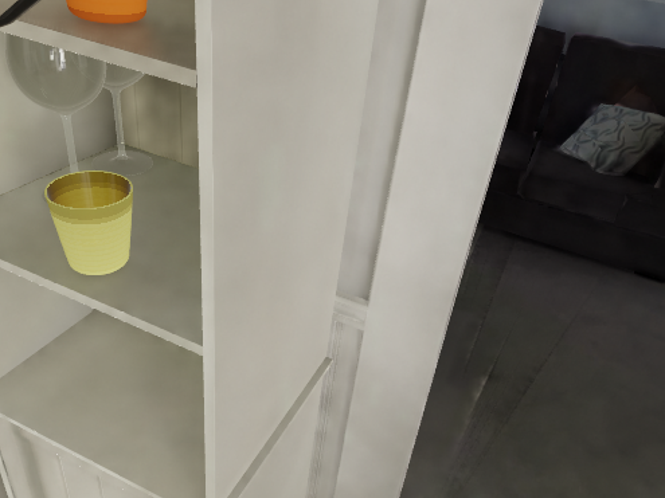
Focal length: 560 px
Let me know the depth of the yellow cup at (101,240). [cm] Just the number.

54.7

Give me the depth of the point at (439,379). [cm] Just the number.

201.6

What's the depth of the point at (453,473) in this frame? [cm] Just the number.

169.8

Quick one: the point at (116,275) or the point at (319,447), which is farther out from the camera?

point at (319,447)

Tell me whether the point at (348,486) is closer to the camera than the point at (358,71).

No

